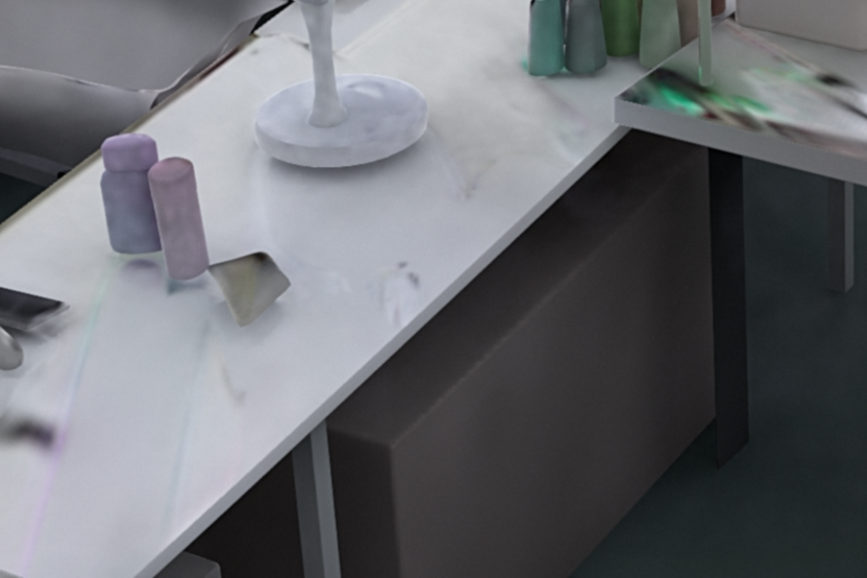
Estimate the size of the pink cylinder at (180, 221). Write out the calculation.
True size ≈ 15.7 cm
Edge pixels: (168, 157), (191, 279)
Apparent size = √((191 − 168)² + (279 − 157)²) = 124 px
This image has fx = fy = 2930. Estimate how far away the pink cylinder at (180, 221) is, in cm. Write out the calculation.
Depth = focal length × true size ÷ apparent size = 2930 × 15.7 ÷ 124 = 371.0 cm
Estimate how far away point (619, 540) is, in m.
4.21
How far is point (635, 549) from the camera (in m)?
4.19
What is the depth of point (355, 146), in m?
3.83
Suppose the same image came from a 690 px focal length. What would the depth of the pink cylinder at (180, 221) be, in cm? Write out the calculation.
Depth = focal length × true size ÷ apparent size = 690 × 15.7 ÷ 124 = 87.4 cm
